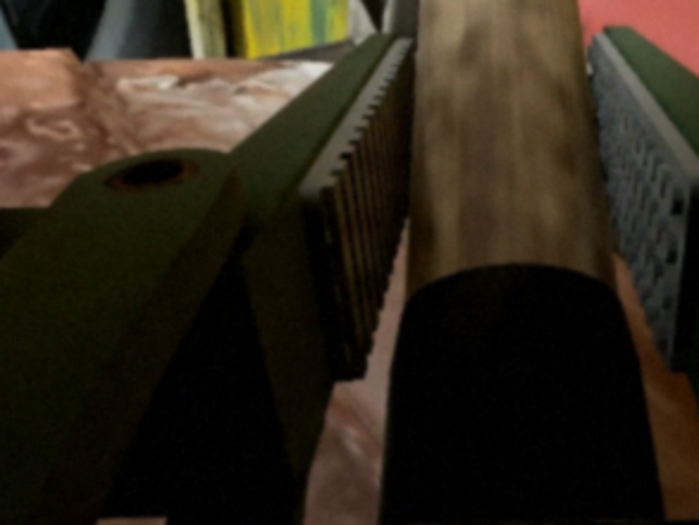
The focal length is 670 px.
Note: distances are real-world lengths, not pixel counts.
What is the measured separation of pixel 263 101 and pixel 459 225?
0.829 ft

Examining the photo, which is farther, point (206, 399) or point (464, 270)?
point (464, 270)

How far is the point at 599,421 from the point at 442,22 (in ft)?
0.229

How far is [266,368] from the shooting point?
52 mm

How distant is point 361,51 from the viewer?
0.105 m

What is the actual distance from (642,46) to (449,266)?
4.7cm

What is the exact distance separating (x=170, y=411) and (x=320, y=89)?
0.047m

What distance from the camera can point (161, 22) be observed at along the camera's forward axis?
47.61 inches

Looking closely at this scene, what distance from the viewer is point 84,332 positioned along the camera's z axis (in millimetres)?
33

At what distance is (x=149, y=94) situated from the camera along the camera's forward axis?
301mm

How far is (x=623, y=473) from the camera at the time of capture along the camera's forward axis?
0.063 meters

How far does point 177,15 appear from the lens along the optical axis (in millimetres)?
1229

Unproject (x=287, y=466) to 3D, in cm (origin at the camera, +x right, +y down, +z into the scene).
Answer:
(-0.4, 1.6, 5.7)

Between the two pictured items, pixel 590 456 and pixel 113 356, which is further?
pixel 590 456

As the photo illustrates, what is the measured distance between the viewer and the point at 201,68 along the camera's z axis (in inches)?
13.01

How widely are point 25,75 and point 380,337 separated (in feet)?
0.601

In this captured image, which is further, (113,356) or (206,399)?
(206,399)

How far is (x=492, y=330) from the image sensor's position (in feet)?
0.232

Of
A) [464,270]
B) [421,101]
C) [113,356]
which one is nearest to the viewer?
[113,356]

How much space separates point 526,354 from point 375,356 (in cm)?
14.3

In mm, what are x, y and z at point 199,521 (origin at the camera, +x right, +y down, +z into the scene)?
(-12, 21, 61)

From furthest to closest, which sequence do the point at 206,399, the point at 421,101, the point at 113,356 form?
the point at 421,101 → the point at 206,399 → the point at 113,356

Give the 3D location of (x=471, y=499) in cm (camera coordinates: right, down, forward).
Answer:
(1.2, 2.2, 6.2)
